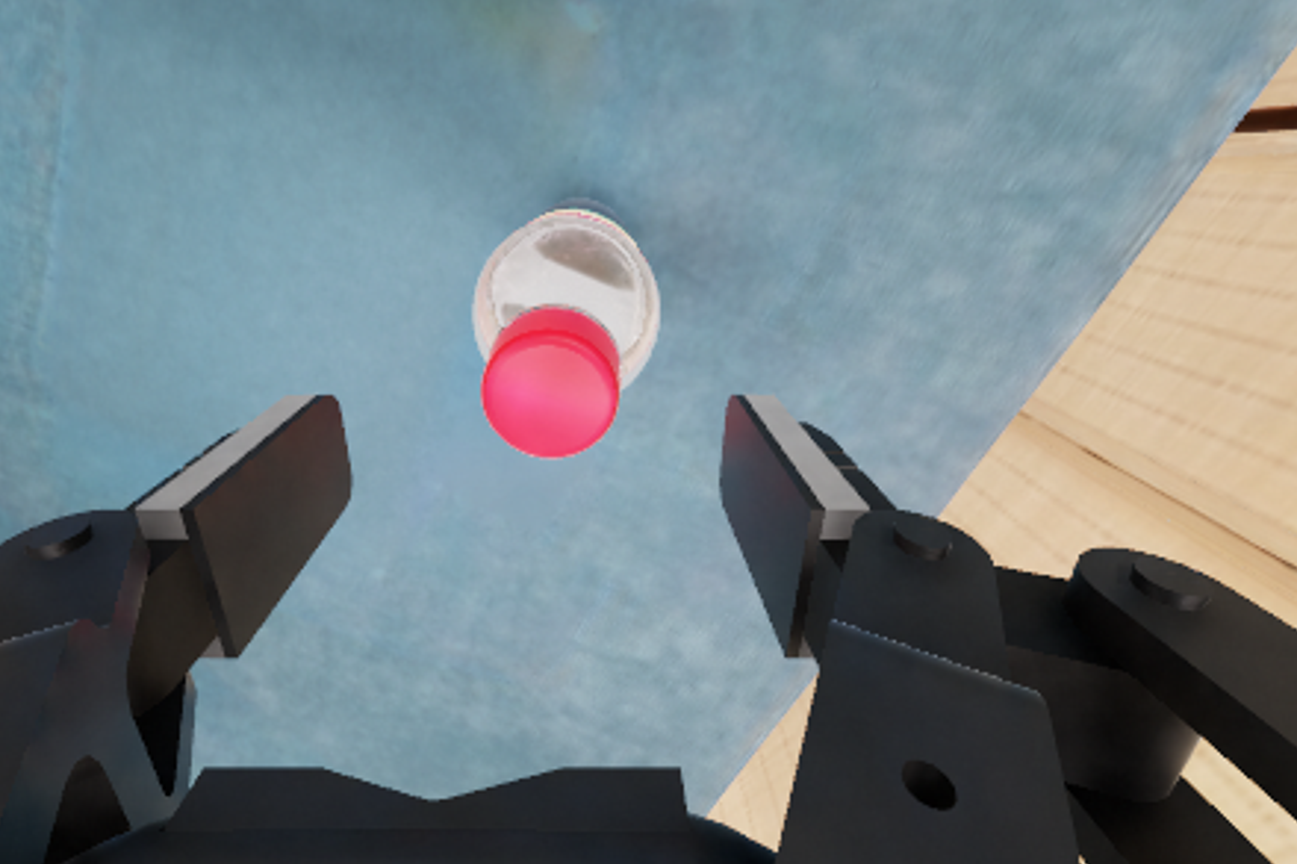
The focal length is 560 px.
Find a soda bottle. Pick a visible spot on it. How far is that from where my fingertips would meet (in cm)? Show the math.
Where the fingertips would meet: pixel (533, 443), depth: about 10.0 cm
Soda bottle: pixel (570, 252), depth: about 15.8 cm
Ahead = object depth - fingertip depth = 15.8 - 10.0 = 5.8 cm
Right of the fingertips: about 0.5 cm
Down from the fingertips: about -4.8 cm
Total distance = sqrt(ahead^2 + right^2 + down^2) = sqrt(5.8^2 + 0.5^2 + (-4.8)^2) = 7.5 cm
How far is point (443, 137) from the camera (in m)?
0.322
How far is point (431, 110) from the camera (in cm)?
31.8
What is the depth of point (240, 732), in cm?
49.6
